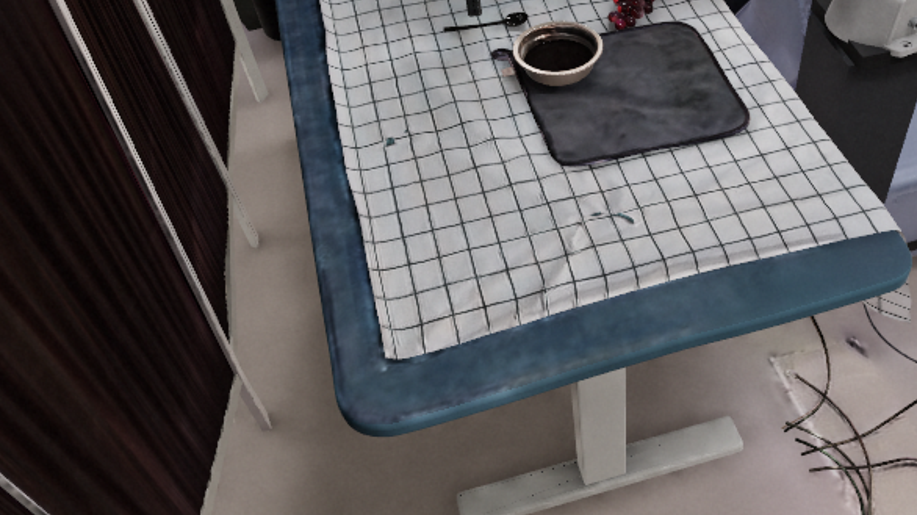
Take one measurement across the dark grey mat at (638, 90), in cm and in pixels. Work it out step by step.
Physical size ≈ 29.4 cm
Edge pixels: (530, 109), (726, 76)
Apparent size = √((726 − 530)² + (109 − 76)²) = 199 px
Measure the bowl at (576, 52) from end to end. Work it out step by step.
Physical size ≈ 12.9 cm
Edge pixels: (513, 53), (600, 53)
Apparent size = 600 − 513 = 87 px
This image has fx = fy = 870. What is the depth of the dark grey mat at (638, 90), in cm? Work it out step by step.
Depth = focal length × physical size / apparent size = 870 × 29.4 / 199 = 128.5 cm
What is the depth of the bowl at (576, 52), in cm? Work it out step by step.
Depth = focal length × physical size / apparent size = 870 × 12.9 / 87 = 129.0 cm
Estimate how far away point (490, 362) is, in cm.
97.9
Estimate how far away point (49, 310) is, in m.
1.02
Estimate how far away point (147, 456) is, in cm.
123.6
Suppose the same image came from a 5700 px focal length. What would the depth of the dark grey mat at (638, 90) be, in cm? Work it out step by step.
Depth = focal length × physical size / apparent size = 5700 × 29.4 / 199 = 842.1 cm
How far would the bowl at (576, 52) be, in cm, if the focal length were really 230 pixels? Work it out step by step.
Depth = focal length × physical size / apparent size = 230 × 12.9 / 87 = 34.1 cm
